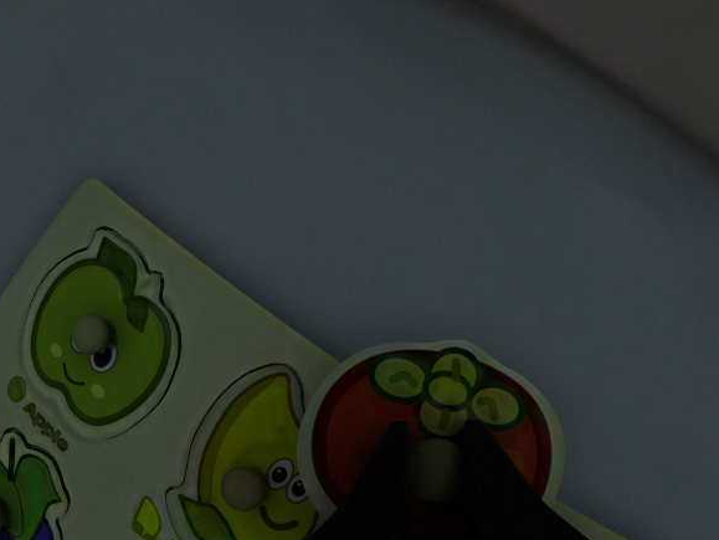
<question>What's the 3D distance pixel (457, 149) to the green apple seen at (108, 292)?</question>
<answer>4.7in.</answer>
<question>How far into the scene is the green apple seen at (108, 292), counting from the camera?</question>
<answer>6.8in.</answer>
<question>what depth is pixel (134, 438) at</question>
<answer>6.3in.</answer>
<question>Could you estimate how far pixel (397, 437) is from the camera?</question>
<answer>3.8in.</answer>
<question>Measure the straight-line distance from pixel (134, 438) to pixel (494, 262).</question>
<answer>4.7in.</answer>
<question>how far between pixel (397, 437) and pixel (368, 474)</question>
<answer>0.6in.</answer>
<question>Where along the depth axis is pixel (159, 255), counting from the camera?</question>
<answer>6.9in.</answer>
